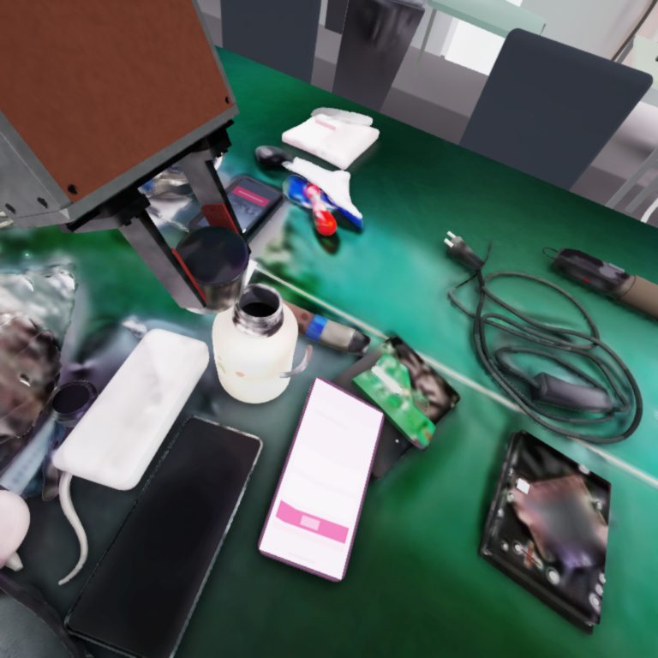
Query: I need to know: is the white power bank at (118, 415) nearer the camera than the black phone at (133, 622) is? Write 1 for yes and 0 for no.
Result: 0
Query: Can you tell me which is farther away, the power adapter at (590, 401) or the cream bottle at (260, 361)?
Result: the power adapter
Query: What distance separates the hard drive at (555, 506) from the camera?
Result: roughly 35.0 centimetres
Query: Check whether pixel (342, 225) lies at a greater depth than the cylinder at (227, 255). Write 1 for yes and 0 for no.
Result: 1
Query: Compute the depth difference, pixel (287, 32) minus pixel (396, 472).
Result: roughly 94.3 centimetres
